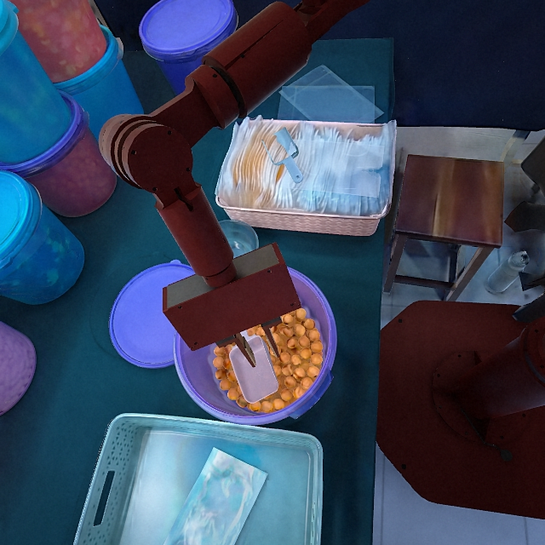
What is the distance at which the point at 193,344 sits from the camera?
0.440 meters

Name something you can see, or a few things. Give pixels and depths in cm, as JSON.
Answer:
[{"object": "brown wooden stool", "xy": [462, 194], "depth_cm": 108.0}, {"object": "light teal basket", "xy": [163, 482], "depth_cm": 58.4}, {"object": "pale cyan bag", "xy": [209, 513], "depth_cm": 55.2}]

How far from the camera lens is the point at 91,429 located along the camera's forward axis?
640 mm

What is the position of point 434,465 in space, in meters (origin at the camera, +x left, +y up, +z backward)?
(-0.432, -0.514, -1.001)

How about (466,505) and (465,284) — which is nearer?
(466,505)

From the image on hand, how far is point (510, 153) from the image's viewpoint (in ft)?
4.758

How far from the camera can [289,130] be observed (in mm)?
757

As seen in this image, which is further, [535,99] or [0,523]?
[535,99]

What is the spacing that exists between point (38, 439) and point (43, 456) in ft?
0.104

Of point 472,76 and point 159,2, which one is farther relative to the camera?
point 472,76

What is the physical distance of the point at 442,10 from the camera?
89.0cm

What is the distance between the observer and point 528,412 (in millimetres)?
1011

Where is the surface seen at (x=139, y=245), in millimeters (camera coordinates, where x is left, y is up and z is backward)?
(282, 57, -794)

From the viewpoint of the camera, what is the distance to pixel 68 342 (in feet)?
2.361

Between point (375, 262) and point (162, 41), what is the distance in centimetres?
63.3

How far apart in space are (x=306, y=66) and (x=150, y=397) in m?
0.855

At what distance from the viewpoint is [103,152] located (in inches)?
14.50

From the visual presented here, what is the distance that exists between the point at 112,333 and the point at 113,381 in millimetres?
89
